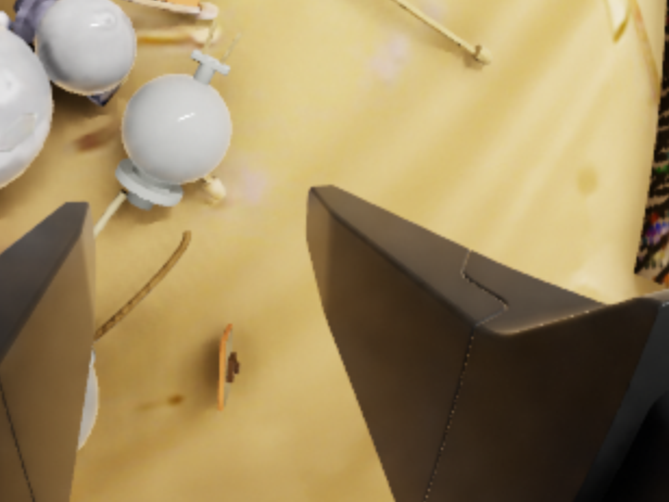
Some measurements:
Q: Need to know how much deeper the small grey ball at pixel 174,140 is than the surface at 53,461.
1) 58 millimetres 2) 37 millimetres
A: 1
Q: From this vantage point, how far off is the surface at 659,137?
1) 194 millimetres 2) 393 millimetres 3) 95 millimetres
A: 1
Q: I'd like the distance from the camera to the surface at 324,257.
1) 222 millimetres 2) 47 millimetres 3) 480 millimetres 4) 102 millimetres
A: 4
Q: Is the surface at 544,372 in front of the surface at 144,203, as seen from the camera?
1) No 2) Yes
A: 2
Q: which one is more distant the surface at 190,135 or the surface at 31,305
1) the surface at 31,305 2) the surface at 190,135
A: 2
Q: Compute the norm of the vector from the small grey ball at pixel 174,140 to the surface at 544,372.
1) 97 millimetres 2) 44 millimetres
A: 1
Q: How far is the surface at 659,137 from the surface at 31,305?
1) 267 millimetres 2) 188 millimetres
A: 2
